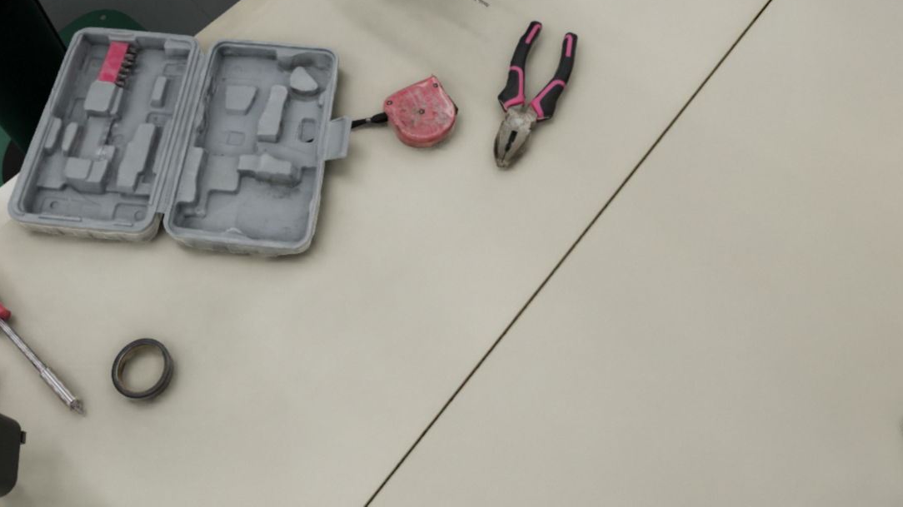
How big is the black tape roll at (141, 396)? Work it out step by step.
True size ≈ 4.3 cm
Opposite edges: (122, 349), (163, 391)
Size in pixels = √((163 − 122)² + (391 − 349)²) = 59 px
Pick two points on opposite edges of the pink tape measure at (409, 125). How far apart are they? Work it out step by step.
True size ≈ 5.7 cm
Opposite edges: (388, 95), (425, 148)
Size in pixels = √((425 − 388)² + (148 − 95)²) = 65 px
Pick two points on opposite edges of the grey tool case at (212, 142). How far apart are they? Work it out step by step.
True size ≈ 26.4 cm
Opposite edges: (38, 124), (345, 156)
Size in pixels = √((345 − 38)² + (156 − 124)²) = 309 px
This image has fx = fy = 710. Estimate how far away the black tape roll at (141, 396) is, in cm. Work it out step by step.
Depth = focal length × true size / size in pixels = 710 × 4.3 / 59 = 51.7 cm
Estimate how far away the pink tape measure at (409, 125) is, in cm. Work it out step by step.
Depth = focal length × true size / size in pixels = 710 × 5.7 / 65 = 62.3 cm
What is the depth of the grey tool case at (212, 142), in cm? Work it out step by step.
Depth = focal length × true size / size in pixels = 710 × 26.4 / 309 = 60.7 cm
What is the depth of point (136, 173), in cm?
58.2
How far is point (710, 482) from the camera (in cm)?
49.4
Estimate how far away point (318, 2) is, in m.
0.699
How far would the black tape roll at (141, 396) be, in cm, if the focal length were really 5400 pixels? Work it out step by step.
Depth = focal length × true size / size in pixels = 5400 × 4.3 / 59 = 393.6 cm
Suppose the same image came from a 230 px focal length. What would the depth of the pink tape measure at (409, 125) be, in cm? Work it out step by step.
Depth = focal length × true size / size in pixels = 230 × 5.7 / 65 = 20.2 cm
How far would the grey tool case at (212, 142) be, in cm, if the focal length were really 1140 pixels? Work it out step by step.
Depth = focal length × true size / size in pixels = 1140 × 26.4 / 309 = 97.4 cm
